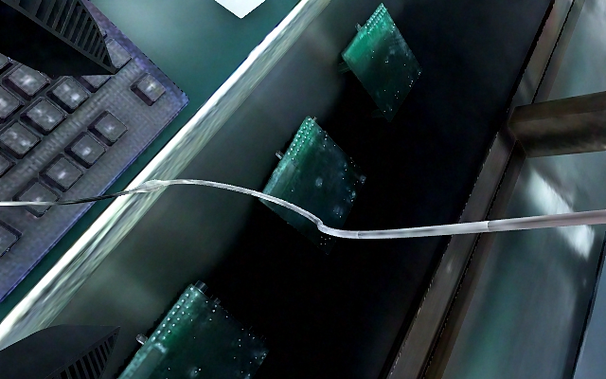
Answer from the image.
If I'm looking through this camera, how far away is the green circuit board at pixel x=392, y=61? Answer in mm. That's 427 mm.
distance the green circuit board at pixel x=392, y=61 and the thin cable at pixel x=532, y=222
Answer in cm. ~39.4 cm
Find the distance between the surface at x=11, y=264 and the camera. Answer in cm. It's 21.8 cm away.
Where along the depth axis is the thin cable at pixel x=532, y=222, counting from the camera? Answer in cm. The camera is 6.5 cm from the thin cable at pixel x=532, y=222.
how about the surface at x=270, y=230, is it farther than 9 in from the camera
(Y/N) Y.
